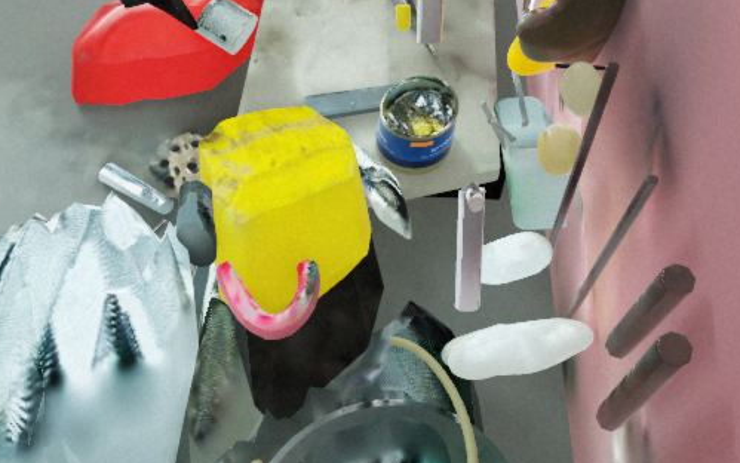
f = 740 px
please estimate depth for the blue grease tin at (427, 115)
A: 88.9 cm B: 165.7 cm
A: 88.9 cm
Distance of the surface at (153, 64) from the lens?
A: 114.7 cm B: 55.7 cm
A: 114.7 cm
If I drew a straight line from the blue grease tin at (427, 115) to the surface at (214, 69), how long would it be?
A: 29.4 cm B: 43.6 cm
B: 43.6 cm
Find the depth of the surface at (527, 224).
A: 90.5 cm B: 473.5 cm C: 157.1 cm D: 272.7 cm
A: 90.5 cm
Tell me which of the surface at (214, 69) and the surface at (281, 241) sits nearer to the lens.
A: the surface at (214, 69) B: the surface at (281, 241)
B: the surface at (281, 241)
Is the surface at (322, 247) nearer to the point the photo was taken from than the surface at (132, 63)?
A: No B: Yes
B: Yes
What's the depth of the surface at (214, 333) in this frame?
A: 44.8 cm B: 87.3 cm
B: 87.3 cm
